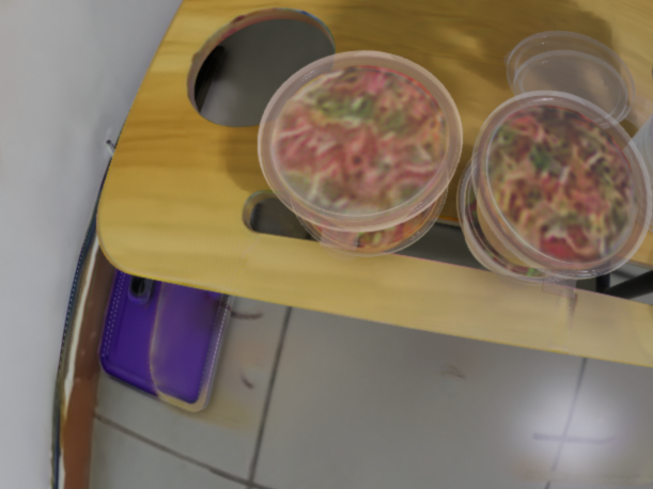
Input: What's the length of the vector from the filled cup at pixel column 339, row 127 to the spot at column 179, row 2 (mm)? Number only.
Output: 445
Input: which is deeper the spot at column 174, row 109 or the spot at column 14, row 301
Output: spot at column 14, row 301
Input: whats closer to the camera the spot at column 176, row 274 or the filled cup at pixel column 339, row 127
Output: filled cup at pixel column 339, row 127
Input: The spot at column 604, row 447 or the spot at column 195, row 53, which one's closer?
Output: spot at column 195, row 53
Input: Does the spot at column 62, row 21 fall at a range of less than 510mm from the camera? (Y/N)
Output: Y.
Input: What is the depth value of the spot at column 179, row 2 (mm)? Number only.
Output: 411
